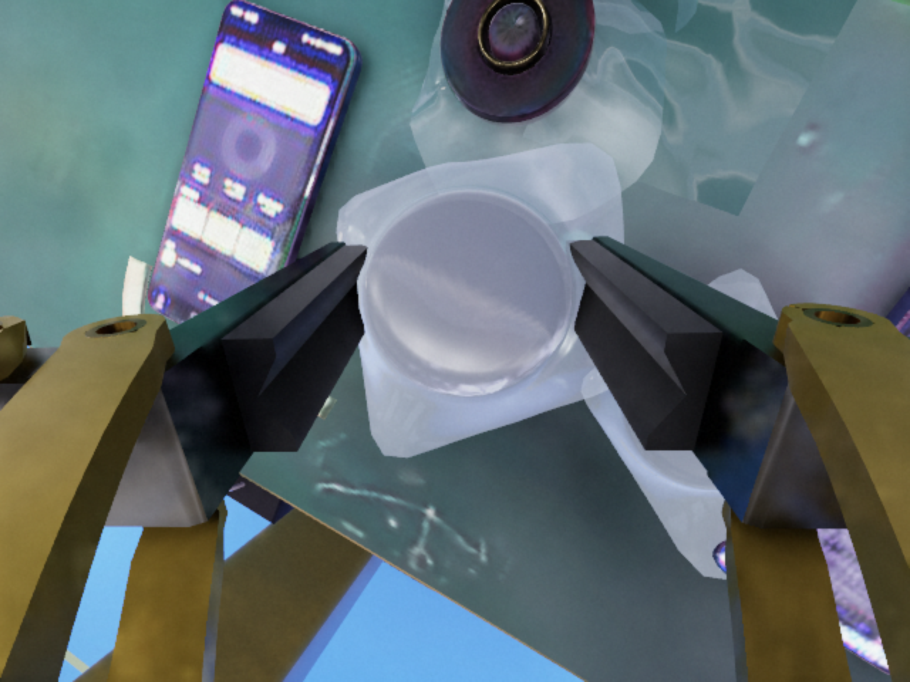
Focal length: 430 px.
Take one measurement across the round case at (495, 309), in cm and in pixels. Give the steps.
Actual size: about 8.2 cm
Endpoints: (470, 162), (515, 421)
Size in pixels = sqrt((515 - 470)^2 + (421 - 162)^2) = 263 px
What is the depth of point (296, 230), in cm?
19.9
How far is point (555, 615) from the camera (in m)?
0.198
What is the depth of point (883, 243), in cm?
15.1
